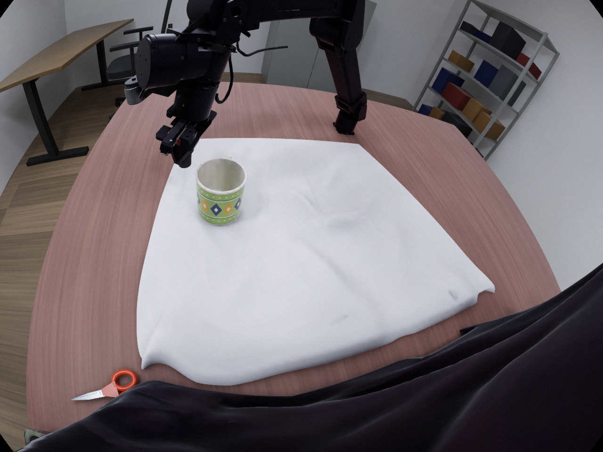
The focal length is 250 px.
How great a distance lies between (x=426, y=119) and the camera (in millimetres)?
1000

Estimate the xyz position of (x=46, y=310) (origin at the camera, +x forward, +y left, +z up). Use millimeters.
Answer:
(238, 405, -135)

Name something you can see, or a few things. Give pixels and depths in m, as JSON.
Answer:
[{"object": "white tablecloth", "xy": [341, 242], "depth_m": 0.455}, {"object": "coffee cup", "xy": [219, 184], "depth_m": 0.433}, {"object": "orange handled scissors", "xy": [109, 391], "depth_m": 0.211}]

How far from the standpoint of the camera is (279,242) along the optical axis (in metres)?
0.421

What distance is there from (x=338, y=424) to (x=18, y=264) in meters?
1.747

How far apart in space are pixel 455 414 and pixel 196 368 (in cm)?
28.7

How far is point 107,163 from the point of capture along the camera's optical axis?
43.3cm

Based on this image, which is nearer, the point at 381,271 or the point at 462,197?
the point at 381,271

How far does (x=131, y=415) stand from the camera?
137 mm

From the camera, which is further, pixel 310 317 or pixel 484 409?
pixel 310 317

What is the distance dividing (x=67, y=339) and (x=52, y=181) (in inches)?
66.85

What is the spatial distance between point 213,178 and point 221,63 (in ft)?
0.684

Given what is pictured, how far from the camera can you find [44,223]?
0.954 meters

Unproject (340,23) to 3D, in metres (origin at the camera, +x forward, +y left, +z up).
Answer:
(0.337, -0.068, 0.352)

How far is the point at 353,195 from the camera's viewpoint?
53.9 centimetres

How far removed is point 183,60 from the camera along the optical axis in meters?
0.211

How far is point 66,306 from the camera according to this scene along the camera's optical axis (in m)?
0.256

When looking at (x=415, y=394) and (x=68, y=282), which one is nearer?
(x=415, y=394)
